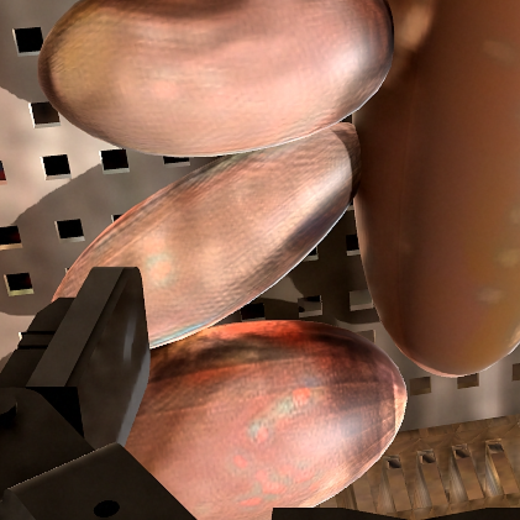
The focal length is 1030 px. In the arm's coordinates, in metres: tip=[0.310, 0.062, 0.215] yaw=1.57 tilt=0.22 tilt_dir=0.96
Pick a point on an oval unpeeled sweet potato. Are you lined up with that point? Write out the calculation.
Oval unpeeled sweet potato: pixel (157, 89)
Spot straight below the gripper: (318, 45)
Gap right in the image ≈ -0.043 m
Gap up in the image ≈ -0.011 m
Image right, in the arm's axes = (cos(yaw), sin(yaw)) = (cos(1.57), sin(1.57)) = (0.001, 1.000)
Image up, in the arm's axes = (-sin(yaw), cos(yaw)) = (-1.000, 0.001)
Move = gap right × image right + gap up × image up = -0.043 × (0.001, 1.000) + (-0.011) × (-1.000, 0.001) = (0.011, -0.043) m
Goal = tip + move = (0.310, 0.062) + (0.011, -0.043) = (0.321, 0.019) m
Distance to move = √(0.011² + (-0.043)²) = 0.044 m
Lined up (within 0.02 m)? 0.044 ≥ 0.02, so no
